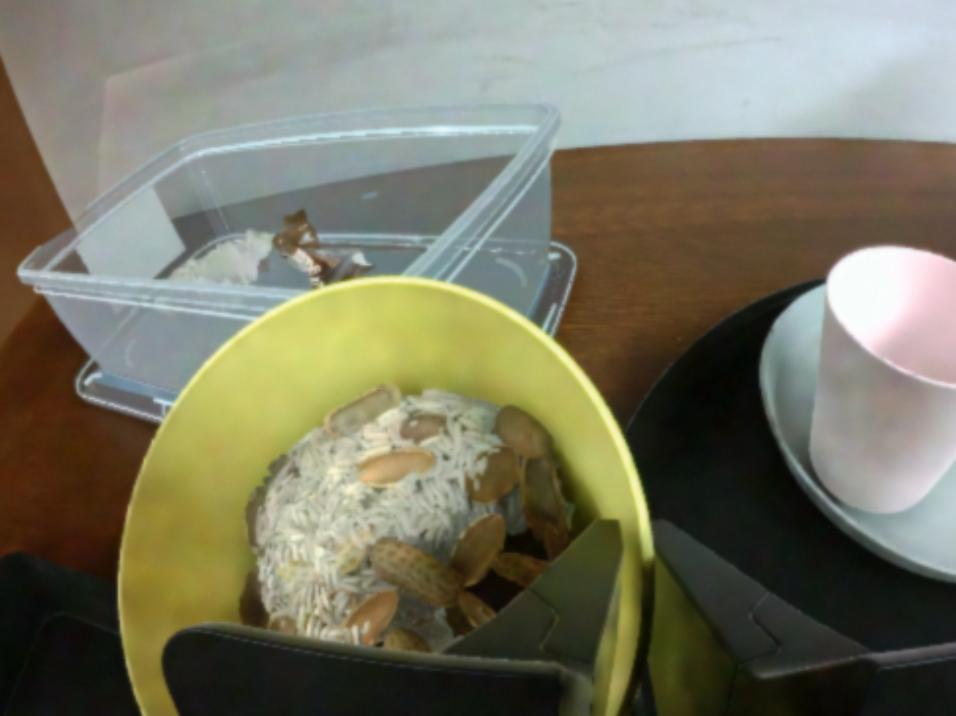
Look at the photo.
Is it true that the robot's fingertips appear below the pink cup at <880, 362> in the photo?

yes

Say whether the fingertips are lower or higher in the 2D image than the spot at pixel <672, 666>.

higher

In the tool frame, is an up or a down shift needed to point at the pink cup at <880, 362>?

up

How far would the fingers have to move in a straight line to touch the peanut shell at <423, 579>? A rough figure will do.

around 0.04 meters

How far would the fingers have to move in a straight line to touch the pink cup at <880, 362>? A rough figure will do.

around 0.11 meters

